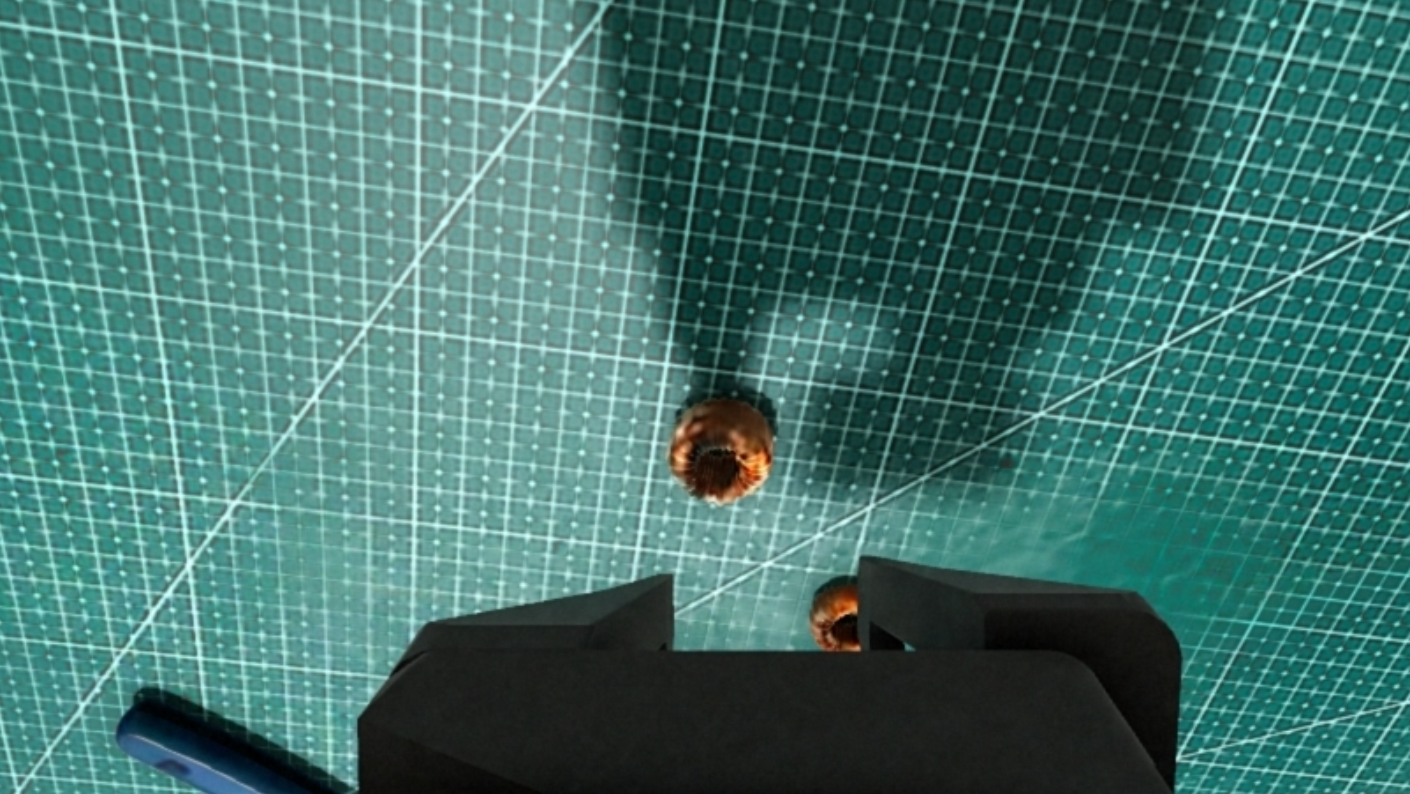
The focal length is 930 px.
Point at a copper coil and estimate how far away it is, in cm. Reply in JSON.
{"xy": [743, 425], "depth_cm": 18.6}
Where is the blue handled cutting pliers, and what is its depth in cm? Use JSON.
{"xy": [175, 743], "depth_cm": 22.3}
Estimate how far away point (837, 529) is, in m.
0.209
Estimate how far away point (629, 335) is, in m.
0.186
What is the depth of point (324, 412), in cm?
19.2
